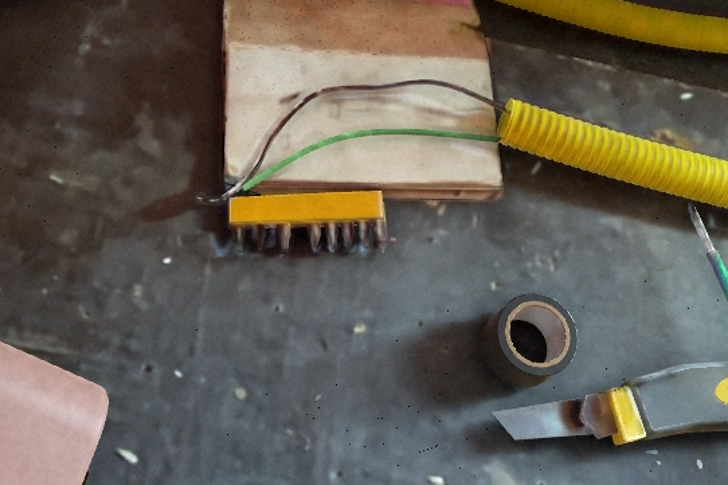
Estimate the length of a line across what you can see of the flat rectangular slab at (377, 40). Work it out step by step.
Real size: about 14.6 cm
Opposite edges: (221, 43), (484, 39)
Apparent size = sqrt((484 - 221)^2 + (43 - 39)^2) = 263 px
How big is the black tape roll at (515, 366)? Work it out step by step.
Real size: about 4.7 cm
Opposite edges: (495, 375), (564, 307)
Apparent size = sqrt((564 - 495)^2 + (375 - 307)^2) = 97 px
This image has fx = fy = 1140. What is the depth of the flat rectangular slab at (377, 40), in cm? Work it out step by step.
Distance = focal length * real size / apparent size = 1140 * 14.6 / 263 = 63.3 cm
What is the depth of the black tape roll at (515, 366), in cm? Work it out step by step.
Distance = focal length * real size / apparent size = 1140 * 4.7 / 97 = 55.2 cm
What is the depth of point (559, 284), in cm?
58.6
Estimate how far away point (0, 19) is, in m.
0.60
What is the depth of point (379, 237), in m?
0.57
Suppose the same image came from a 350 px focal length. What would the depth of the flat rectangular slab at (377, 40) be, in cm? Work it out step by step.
Distance = focal length * real size / apparent size = 350 * 14.6 / 263 = 19.4 cm
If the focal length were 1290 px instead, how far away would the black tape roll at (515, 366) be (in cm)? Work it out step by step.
Distance = focal length * real size / apparent size = 1290 * 4.7 / 97 = 62.5 cm
